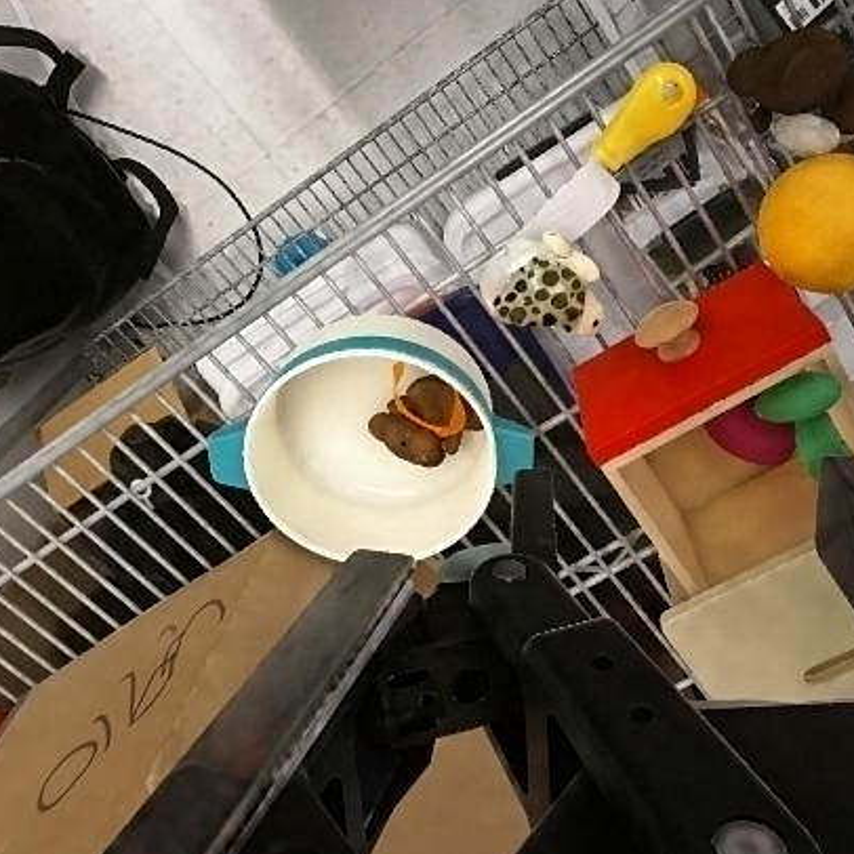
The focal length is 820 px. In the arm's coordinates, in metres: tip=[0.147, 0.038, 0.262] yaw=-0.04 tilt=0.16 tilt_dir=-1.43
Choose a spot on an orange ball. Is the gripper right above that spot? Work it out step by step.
Orange ball: at (808, 211)
Spot straight below the gripper: (570, 195)
Offset right in the image ≈ 0.103 m
Offset up in the image ≈ -0.002 m
Image right, in the arm's axes = (cos(yaw), sin(yaw)) = (cos(-0.04), sin(-0.04)) = (0.999, -0.040)
Image up, in the arm's axes = (-sin(yaw), cos(yaw)) = (0.040, 0.999)
Move = offset right · image right + offset up · image up = 0.103 · (0.999, -0.040) + (-0.002) · (0.040, 0.999) = (0.103, -0.006) m
Goal = tip + move = (0.147, 0.038) + (0.103, -0.006) = (0.250, 0.032) m
Length of the move = √(0.103² + (-0.006)²) = 0.103 m
Lined up (within 0.02 m)? 0.103 ≥ 0.02, so no
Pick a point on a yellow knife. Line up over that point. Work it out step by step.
Yellow knife: at (632, 127)
Spot straight below the gripper: (570, 195)
Offset right in the image ≈ 0.030 m
Offset up in the image ≈ 0.032 m
Image right, in the arm's axes = (cos(yaw), sin(yaw)) = (cos(-0.04), sin(-0.04)) = (0.999, -0.040)
Image up, in the arm's axes = (-sin(yaw), cos(yaw)) = (0.040, 0.999)
Move = offset right · image right + offset up · image up = 0.030 · (0.999, -0.040) + 0.032 · (0.040, 0.999) = (0.031, 0.031) m
Goal = tip + move = (0.147, 0.038) + (0.031, 0.031) = (0.178, 0.069) m
Length of the move = √(0.031² + 0.031²) = 0.044 m
Already lined up (within 0.02 m)? 0.044 ≥ 0.02, so no
